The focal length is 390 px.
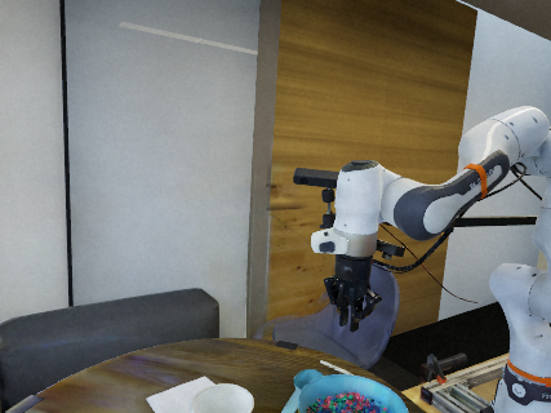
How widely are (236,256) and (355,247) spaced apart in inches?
64.20

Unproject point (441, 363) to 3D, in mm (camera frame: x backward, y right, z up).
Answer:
(-1269, 556, -523)

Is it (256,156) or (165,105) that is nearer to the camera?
(165,105)

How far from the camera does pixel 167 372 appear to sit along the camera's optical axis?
0.81 meters

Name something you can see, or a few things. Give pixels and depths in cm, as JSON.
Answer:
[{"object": "bowl", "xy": [364, 383], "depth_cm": 68.4}]

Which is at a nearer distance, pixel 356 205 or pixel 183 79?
pixel 356 205

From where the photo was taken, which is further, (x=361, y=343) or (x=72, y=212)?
(x=361, y=343)

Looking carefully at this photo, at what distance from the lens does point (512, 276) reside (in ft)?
2.94

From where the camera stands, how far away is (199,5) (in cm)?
195.4

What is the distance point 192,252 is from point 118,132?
0.73m

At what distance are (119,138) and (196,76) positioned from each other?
0.50m

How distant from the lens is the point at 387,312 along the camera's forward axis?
2138 mm

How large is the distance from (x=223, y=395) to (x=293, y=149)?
1930 mm

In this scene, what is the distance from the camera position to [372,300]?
748mm

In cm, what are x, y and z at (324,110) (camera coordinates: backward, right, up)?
(-247.3, 31.7, 61.8)

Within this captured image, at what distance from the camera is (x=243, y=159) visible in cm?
222.0

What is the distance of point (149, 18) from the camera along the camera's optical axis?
1843 millimetres

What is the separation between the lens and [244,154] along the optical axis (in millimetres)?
2219
